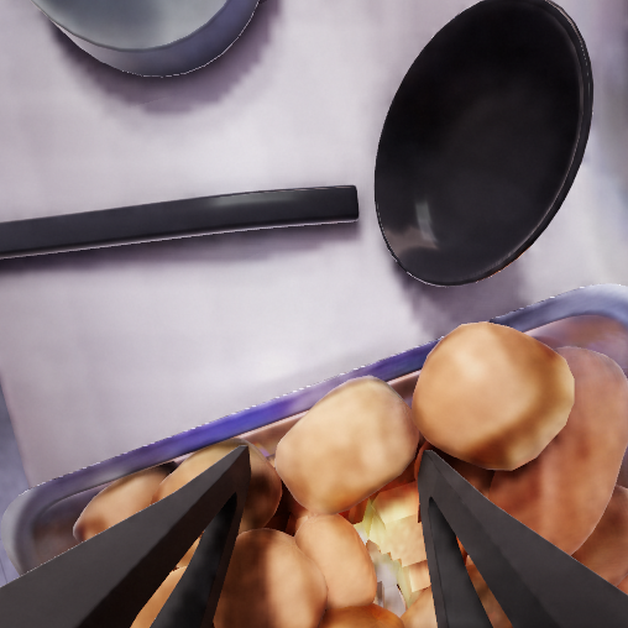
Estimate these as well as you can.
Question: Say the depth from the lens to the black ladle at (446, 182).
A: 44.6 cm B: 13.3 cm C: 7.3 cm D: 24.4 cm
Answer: B: 13.3 cm

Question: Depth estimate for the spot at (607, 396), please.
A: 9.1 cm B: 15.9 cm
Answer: A: 9.1 cm

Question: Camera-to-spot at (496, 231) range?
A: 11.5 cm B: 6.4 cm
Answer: A: 11.5 cm

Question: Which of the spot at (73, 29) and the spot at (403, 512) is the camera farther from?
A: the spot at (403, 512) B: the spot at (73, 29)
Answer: B: the spot at (73, 29)

